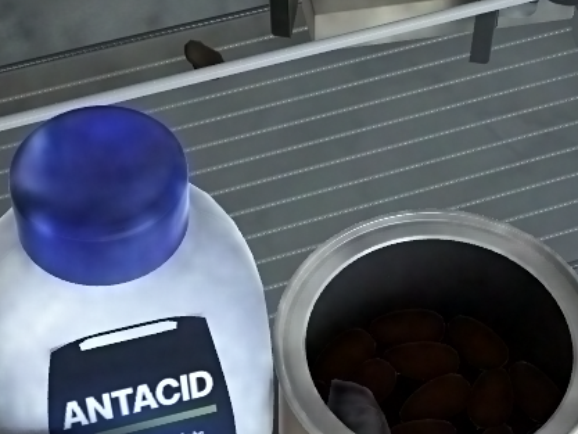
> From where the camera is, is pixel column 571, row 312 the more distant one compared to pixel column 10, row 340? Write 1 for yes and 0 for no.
1
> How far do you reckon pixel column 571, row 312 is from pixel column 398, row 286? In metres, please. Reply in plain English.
Around 0.061 m.
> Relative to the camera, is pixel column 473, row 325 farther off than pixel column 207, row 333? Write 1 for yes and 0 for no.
1
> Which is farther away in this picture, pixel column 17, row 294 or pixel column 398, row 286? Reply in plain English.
Pixel column 398, row 286, I'd say.
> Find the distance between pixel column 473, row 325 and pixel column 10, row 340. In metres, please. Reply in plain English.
My estimate is 0.150 m.
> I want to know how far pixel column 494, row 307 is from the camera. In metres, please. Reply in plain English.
That's 0.431 m.
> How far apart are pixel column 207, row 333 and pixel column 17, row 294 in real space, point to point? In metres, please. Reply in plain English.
About 0.043 m.
